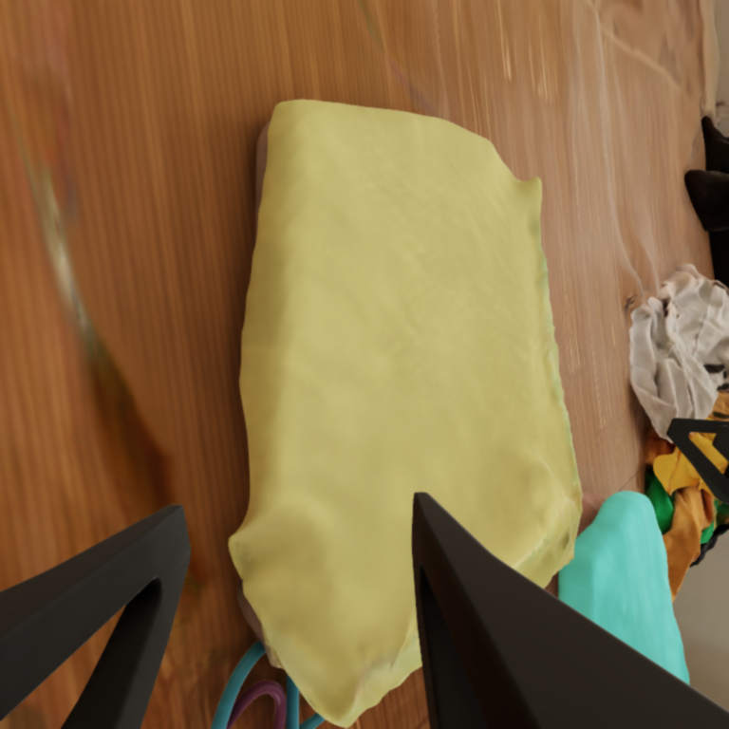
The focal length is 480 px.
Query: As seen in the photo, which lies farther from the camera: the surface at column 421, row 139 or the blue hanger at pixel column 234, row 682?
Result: The surface at column 421, row 139
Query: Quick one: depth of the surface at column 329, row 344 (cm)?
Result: 21.6 centimeters
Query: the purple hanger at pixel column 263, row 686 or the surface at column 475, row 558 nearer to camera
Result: The surface at column 475, row 558
